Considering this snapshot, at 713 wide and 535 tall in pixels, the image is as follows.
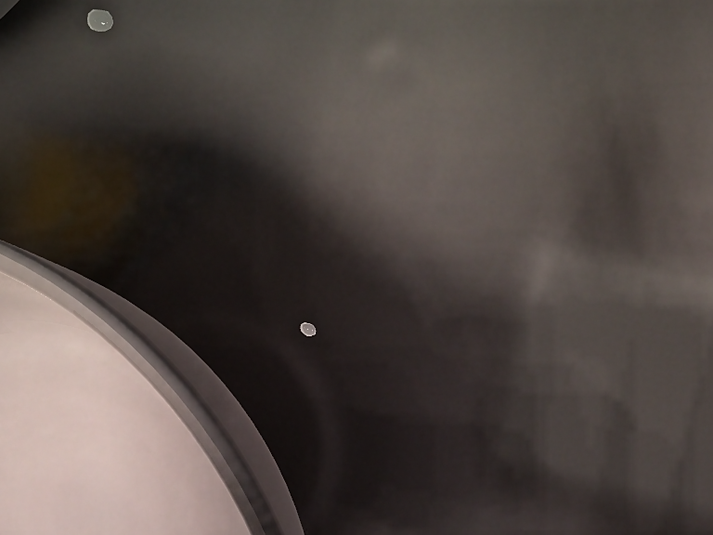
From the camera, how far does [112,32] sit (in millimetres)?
170

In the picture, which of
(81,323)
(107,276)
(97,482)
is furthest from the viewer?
(107,276)

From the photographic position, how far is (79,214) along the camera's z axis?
176mm

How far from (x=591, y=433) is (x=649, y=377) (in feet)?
0.04

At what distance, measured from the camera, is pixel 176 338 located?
4.43 inches

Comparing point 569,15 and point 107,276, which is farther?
point 107,276

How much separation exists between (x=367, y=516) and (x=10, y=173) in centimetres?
9.9

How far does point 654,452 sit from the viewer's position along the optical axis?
0.496 ft

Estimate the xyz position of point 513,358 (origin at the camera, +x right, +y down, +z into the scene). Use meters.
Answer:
(0.027, 0.016, 0.156)

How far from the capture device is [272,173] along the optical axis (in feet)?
0.54

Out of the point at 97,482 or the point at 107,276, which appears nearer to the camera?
the point at 97,482

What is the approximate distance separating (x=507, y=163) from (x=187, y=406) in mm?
82

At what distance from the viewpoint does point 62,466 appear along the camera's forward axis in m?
0.15

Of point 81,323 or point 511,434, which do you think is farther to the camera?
point 511,434

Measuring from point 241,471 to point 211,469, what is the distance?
50mm

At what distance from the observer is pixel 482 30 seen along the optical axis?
0.496 ft

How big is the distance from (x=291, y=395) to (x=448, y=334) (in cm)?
3.3

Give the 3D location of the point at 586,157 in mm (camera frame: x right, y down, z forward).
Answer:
(38, -18, 149)

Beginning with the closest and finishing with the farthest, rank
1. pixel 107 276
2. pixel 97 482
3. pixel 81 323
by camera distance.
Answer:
pixel 81 323 → pixel 97 482 → pixel 107 276

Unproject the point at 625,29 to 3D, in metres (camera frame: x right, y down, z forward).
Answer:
(0.043, -0.038, 0.145)

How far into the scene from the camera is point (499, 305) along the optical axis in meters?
0.15

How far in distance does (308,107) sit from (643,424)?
0.262ft

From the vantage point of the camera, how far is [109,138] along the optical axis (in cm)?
17.3
